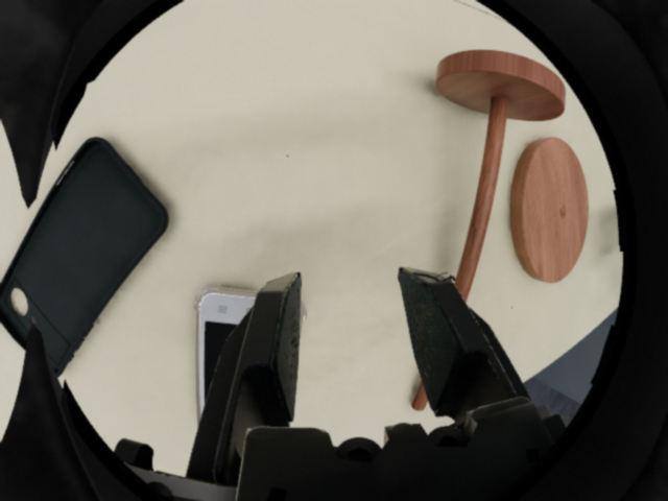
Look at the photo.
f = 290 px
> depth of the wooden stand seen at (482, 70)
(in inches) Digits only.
4.7
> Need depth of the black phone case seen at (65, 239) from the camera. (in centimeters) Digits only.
12.3
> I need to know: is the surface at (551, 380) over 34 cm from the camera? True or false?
True
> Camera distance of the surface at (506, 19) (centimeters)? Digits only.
1.0
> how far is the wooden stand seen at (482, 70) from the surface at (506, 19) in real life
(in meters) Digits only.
0.152
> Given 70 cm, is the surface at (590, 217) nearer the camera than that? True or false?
True
